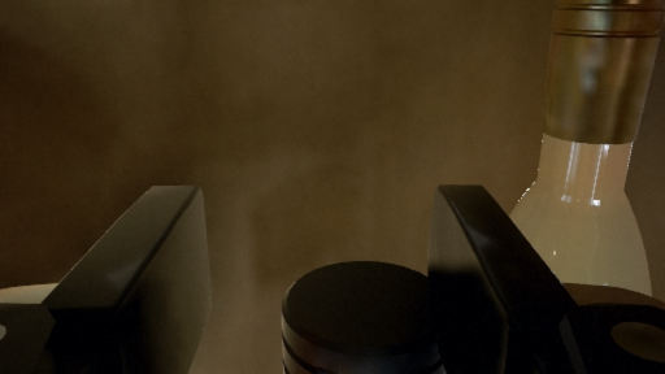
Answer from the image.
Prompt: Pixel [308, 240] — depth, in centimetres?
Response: 13.4

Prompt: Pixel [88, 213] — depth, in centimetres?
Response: 9.2

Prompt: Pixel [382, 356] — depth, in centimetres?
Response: 8.0

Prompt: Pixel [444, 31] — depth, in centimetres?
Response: 15.7

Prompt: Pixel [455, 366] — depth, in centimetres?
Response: 6.7

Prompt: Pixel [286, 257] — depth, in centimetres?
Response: 13.0

